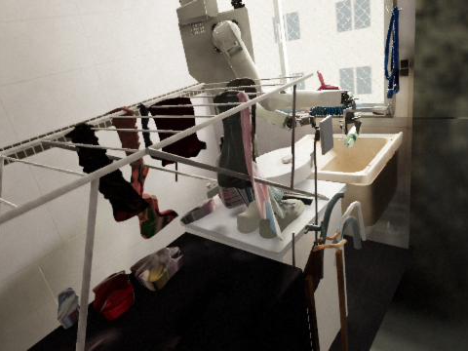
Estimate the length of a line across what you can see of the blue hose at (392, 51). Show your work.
True size ≈ 44.3 cm
Opposite edges: (391, 98), (394, 7)
Size in the image = √((394 - 391)² + (98 - 7)²) = 91 px
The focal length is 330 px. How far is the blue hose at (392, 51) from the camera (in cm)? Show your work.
Distance from the camera = focal length × true size / size in the image = 330 × 44.3 / 91 = 160.6 cm
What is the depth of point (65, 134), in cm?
102.6
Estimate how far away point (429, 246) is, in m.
2.23
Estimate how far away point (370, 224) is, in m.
1.68
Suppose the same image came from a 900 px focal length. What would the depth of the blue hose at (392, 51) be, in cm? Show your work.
Distance from the camera = focal length × true size / size in the image = 900 × 44.3 / 91 = 438.1 cm
